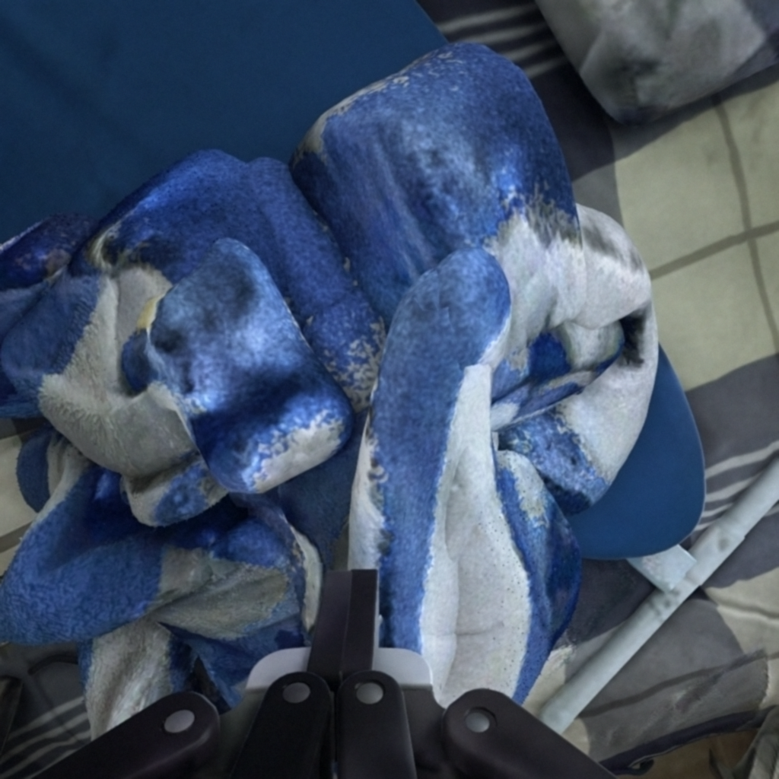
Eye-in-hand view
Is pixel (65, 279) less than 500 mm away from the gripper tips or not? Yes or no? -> yes
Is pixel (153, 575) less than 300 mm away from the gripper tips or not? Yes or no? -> yes
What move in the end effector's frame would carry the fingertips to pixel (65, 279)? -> left by 136 mm, then up by 70 mm, then forward by 136 mm
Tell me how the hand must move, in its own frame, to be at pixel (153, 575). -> left by 103 mm, then down by 67 mm, then forward by 115 mm
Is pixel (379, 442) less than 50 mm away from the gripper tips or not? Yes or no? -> no
